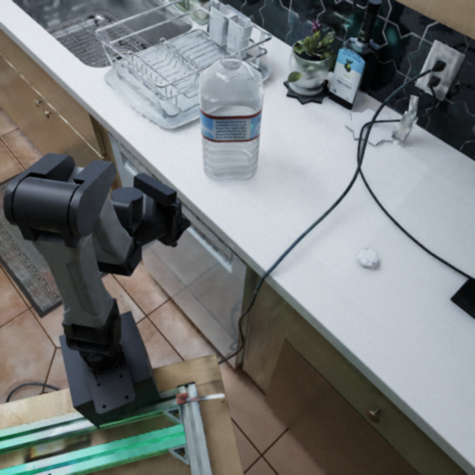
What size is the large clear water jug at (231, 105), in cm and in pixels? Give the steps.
Physical span ≈ 29.8 cm
Endpoints: (231, 48), (231, 181)
Span in pixels = 181 − 48 = 133 px
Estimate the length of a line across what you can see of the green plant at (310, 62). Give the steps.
Physical span ≈ 17.3 cm
Endpoints: (293, 91), (328, 33)
Span in pixels = √((328 − 293)² + (91 − 33)²) = 68 px
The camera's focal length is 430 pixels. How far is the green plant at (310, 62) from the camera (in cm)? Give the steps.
Depth = focal length × physical span ÷ span in pixels = 430 × 17.3 ÷ 68 = 109.4 cm
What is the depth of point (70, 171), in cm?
59.1
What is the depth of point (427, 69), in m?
1.07
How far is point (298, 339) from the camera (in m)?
1.03
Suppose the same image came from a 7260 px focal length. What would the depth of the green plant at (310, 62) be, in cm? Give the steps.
Depth = focal length × physical span ÷ span in pixels = 7260 × 17.3 ÷ 68 = 1847.0 cm
